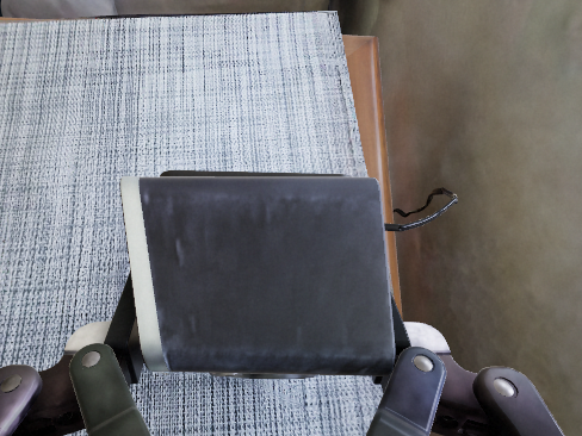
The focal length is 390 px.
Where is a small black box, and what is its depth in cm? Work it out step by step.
Pixel: (317, 292)
Opposite edges: (129, 274), (388, 274)
Size in pixels = 388 − 129 = 259 px
Actual size ≈ 7.5 cm
Depth = focal length × actual size ÷ size in pixels = 390 × 7.5 ÷ 259 = 11.3 cm
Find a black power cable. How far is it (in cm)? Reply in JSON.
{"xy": [441, 191], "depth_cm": 22.0}
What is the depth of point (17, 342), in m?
0.223
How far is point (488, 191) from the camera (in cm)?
28.5
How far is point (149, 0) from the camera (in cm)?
55.3
